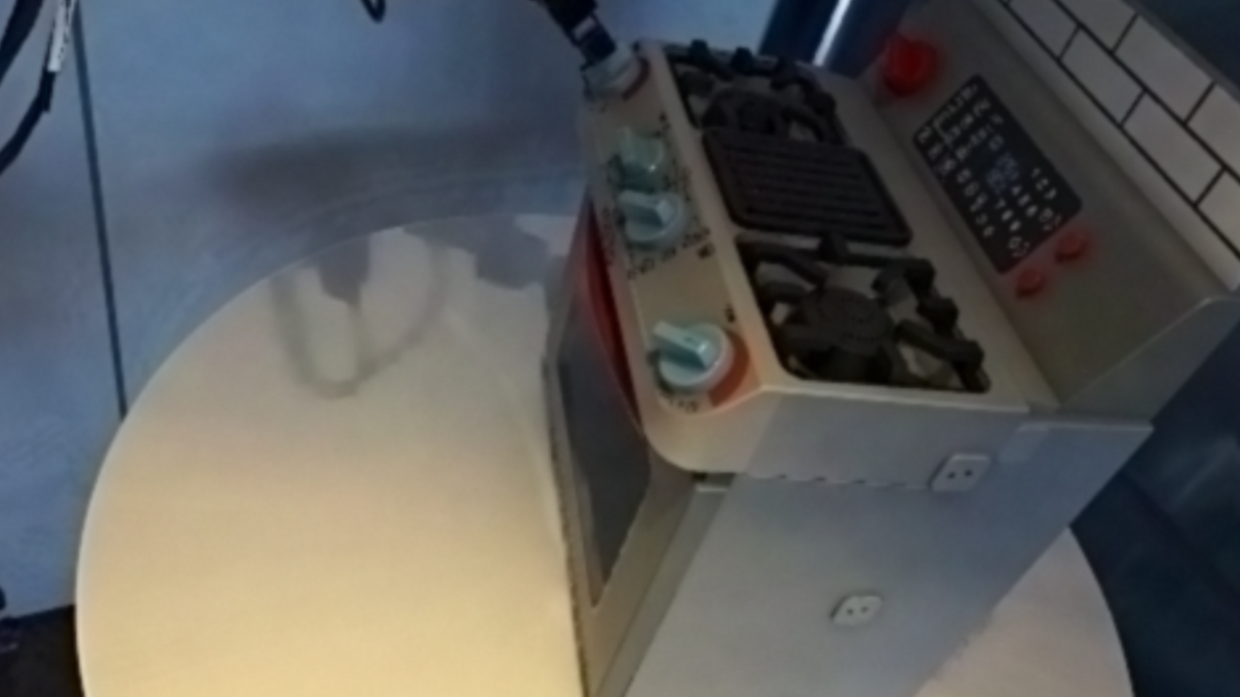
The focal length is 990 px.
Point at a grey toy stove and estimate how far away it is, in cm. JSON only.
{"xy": [988, 318], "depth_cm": 58.1}
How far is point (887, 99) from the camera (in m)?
0.75
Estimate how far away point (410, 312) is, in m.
1.01
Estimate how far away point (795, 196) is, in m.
0.61
